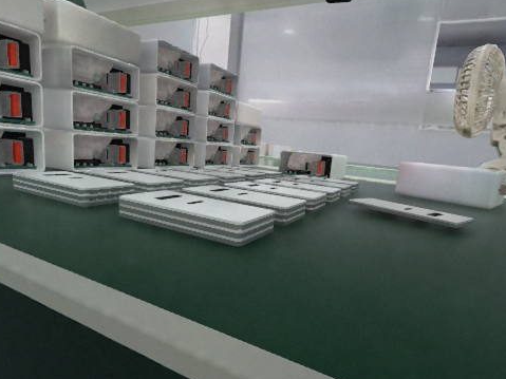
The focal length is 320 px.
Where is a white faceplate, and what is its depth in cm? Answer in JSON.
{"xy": [390, 207], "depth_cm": 15.0}
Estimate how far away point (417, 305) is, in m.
0.062
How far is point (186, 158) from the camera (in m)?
0.310
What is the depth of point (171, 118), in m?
0.283
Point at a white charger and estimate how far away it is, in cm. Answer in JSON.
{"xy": [489, 195], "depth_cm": 20.4}
